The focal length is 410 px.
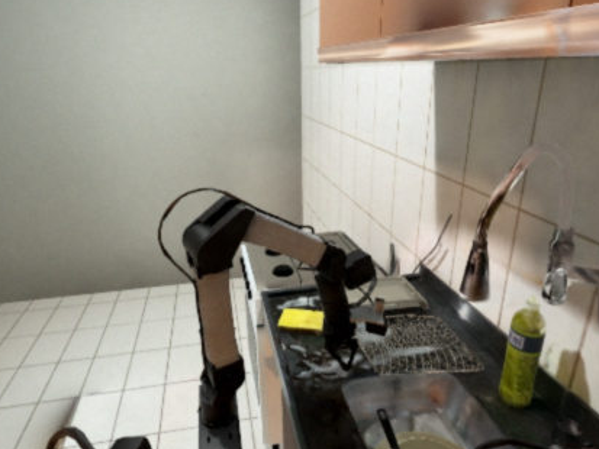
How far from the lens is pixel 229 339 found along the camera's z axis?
74.7 cm

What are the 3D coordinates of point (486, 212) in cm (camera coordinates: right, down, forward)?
(26.8, -1.7, 60.2)

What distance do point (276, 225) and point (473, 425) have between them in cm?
62.0

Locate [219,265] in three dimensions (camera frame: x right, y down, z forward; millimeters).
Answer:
(-131, 68, 665)

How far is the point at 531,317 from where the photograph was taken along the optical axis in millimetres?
788

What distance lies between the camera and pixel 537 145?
59.7cm

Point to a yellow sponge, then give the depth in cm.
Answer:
(303, 322), 109.6 cm

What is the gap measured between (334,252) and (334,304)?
0.120 m

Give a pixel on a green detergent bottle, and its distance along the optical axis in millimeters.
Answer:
(527, 323), 789 millimeters

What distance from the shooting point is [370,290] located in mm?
845

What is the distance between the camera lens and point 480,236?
0.612 m

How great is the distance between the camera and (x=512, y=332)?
81.6cm

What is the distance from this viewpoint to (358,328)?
1097mm

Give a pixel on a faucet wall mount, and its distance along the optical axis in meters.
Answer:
[564,248], 0.677 meters

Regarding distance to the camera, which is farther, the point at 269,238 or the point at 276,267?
the point at 276,267

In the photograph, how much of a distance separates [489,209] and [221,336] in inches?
19.27

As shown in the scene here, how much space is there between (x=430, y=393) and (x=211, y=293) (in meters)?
0.639

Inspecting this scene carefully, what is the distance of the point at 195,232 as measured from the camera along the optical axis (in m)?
0.681

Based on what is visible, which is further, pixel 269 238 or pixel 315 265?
pixel 315 265

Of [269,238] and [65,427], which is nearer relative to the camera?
[65,427]
